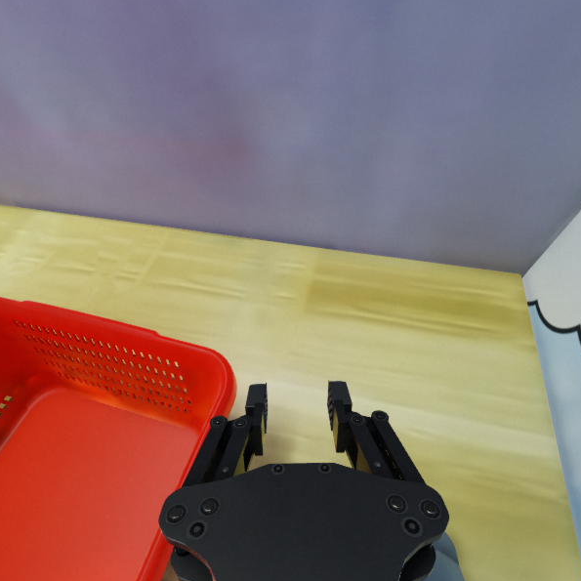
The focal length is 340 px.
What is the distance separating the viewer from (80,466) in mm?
283

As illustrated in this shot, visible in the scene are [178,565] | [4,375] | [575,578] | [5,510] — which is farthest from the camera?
[4,375]

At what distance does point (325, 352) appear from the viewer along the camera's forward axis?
34.3cm

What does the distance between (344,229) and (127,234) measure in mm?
296

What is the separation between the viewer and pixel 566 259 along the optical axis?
0.319 m

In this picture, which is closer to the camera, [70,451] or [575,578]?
[575,578]

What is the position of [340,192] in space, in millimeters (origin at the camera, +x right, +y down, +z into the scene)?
(53, -103, 373)

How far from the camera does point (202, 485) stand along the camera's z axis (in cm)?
10.9

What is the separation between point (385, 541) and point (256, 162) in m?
0.352

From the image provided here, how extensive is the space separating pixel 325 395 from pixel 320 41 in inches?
11.51

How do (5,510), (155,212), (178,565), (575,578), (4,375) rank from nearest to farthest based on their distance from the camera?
(178,565), (575,578), (5,510), (4,375), (155,212)

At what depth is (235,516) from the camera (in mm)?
99

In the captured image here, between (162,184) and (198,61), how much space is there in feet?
0.512

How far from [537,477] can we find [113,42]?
511 mm

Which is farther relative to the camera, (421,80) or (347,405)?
(421,80)

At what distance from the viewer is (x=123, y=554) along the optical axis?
241mm

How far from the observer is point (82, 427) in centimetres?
30.4

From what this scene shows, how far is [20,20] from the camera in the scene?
0.319 meters

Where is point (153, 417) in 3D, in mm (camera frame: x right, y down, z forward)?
(-128, 119, 306)

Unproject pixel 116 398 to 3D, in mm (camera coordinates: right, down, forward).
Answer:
(-166, 104, 314)

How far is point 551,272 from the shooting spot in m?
0.340

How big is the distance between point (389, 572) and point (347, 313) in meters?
0.293

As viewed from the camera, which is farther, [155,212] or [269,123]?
[155,212]
